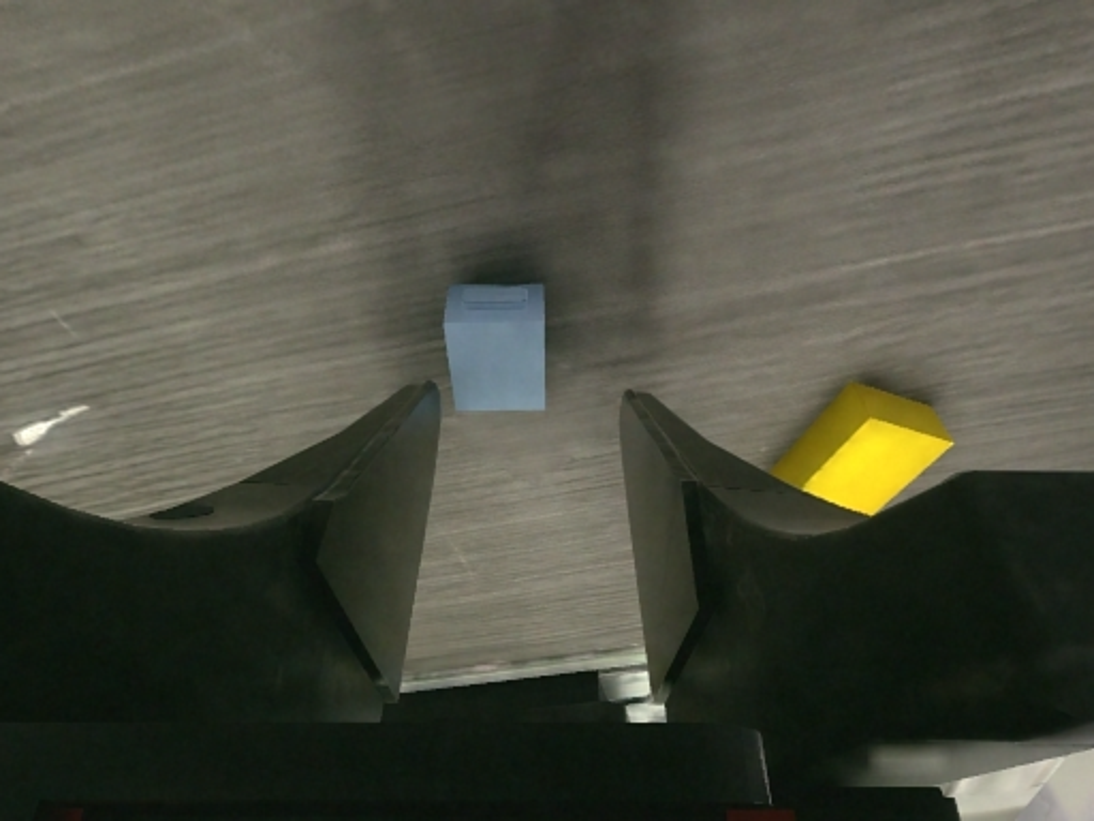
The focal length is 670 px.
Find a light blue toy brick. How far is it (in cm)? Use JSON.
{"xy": [509, 364], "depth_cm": 14.2}
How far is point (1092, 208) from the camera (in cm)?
13.5
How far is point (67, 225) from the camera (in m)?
0.134
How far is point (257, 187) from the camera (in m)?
0.129
